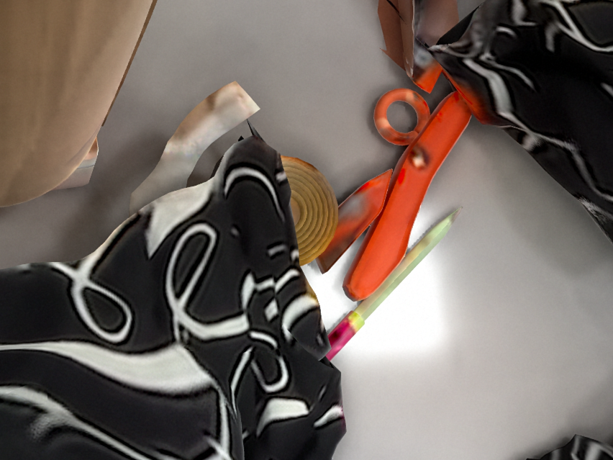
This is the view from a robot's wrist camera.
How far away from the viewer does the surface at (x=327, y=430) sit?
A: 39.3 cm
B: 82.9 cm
A
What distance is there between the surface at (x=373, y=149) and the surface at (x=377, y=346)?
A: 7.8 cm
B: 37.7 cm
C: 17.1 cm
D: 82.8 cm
A
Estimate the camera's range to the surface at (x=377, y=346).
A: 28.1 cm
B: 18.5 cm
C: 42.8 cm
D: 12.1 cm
C
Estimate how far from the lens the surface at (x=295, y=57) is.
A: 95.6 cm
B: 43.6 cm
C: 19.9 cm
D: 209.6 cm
B
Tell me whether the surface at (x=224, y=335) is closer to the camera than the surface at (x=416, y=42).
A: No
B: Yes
B
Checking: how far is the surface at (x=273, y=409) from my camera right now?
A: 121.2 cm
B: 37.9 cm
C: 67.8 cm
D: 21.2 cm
B
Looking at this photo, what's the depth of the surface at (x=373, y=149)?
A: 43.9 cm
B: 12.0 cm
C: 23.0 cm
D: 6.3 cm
A
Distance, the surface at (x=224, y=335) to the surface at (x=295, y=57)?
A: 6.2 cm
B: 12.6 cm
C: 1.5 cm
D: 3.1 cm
B
